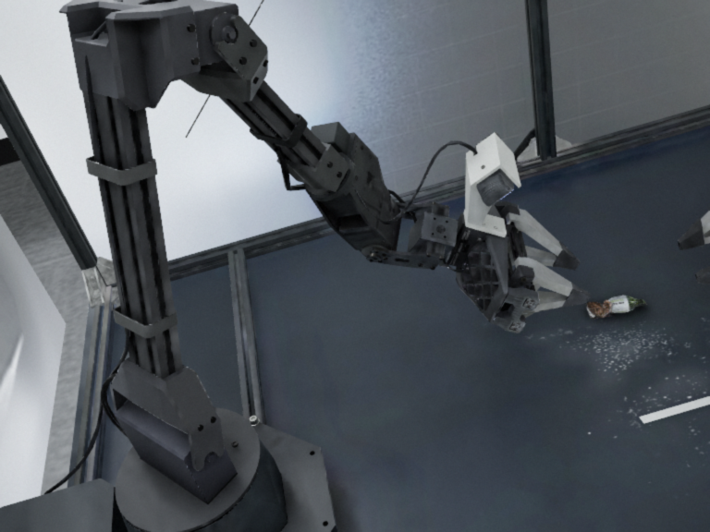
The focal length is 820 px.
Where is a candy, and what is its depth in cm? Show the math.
Location: (630, 303)
Opposite edges: (588, 311), (643, 299)
Size in the image = √((643 - 588)² + (311 - 299)²) = 56 px
Physical size ≈ 5.7 cm
Depth = focal length · physical size / size in the image = 820 · 5.7 / 56 = 83.5 cm
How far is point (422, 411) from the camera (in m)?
0.81
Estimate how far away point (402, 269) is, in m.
0.99
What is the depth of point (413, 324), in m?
0.91
